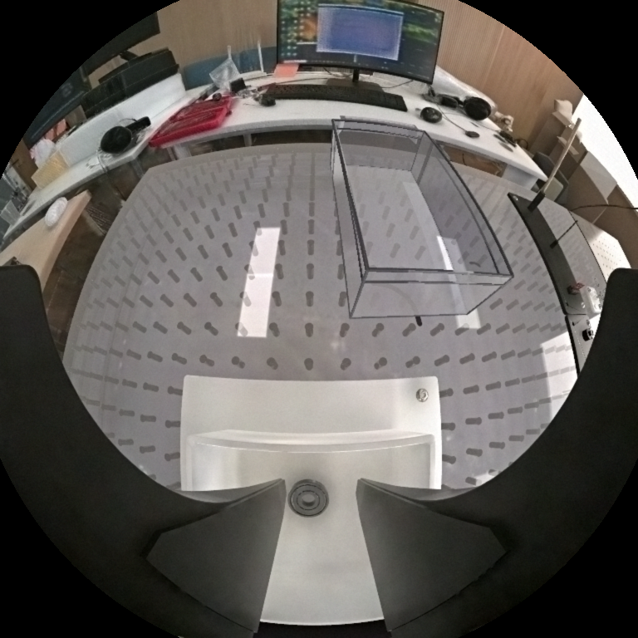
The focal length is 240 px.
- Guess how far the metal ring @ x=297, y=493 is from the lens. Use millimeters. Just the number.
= 112
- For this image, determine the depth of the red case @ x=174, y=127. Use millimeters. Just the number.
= 409
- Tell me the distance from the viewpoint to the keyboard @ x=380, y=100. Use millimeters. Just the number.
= 476
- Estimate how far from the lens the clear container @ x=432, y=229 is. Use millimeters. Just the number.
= 201
